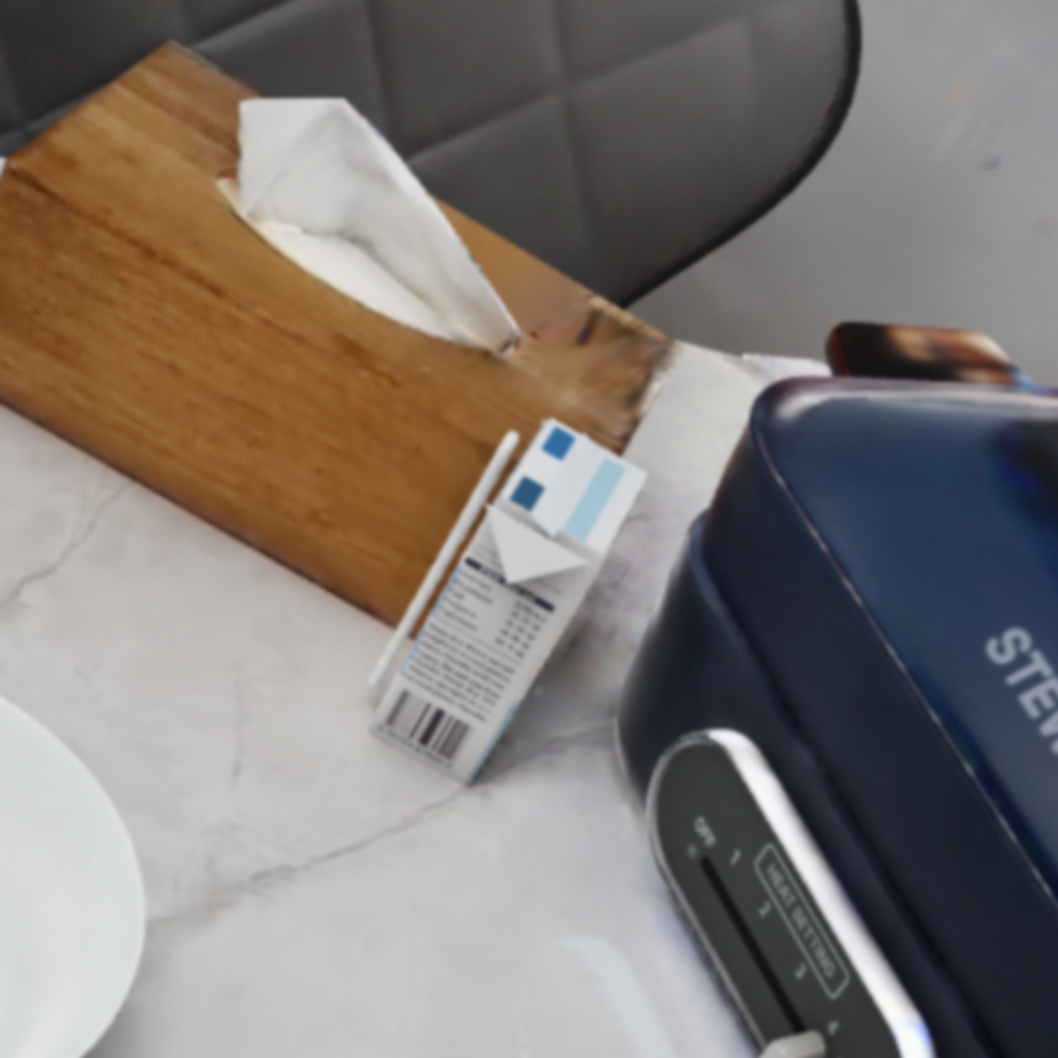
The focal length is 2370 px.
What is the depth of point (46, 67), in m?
1.183
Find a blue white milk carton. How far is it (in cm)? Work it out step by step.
Location: (462, 652)
Opposite edges: (416, 760), (596, 445)
Apparent span = √((596 − 416)² + (760 − 445)²) = 363 px
True span ≈ 12.4 cm
Distance = focal length × true span ÷ apparent span = 2370 × 12.4 ÷ 363 = 81.0 cm
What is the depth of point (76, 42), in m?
1.177
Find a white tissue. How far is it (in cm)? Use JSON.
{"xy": [389, 222], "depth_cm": 82.5}
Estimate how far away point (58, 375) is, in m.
0.812
